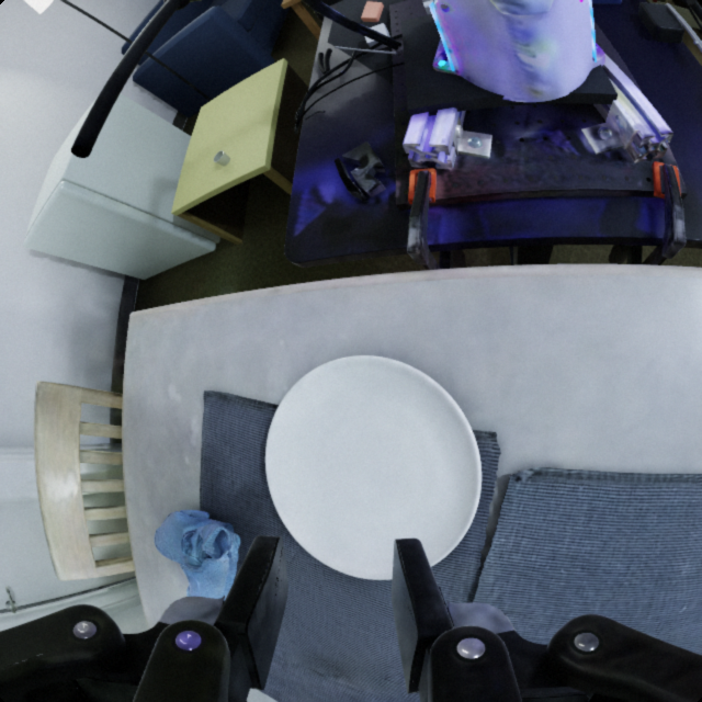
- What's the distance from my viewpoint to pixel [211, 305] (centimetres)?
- 40.5 cm or so.
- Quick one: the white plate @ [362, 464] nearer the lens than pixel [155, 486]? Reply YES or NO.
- YES
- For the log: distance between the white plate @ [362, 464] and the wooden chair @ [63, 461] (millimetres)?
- My estimate is 622 mm.
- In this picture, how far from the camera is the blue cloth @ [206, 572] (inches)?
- The camera is 12.1 in from the blue cloth @ [206, 572].
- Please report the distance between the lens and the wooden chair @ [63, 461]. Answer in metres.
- Approximately 0.477 m.
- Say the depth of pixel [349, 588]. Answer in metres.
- That's 0.278 m.
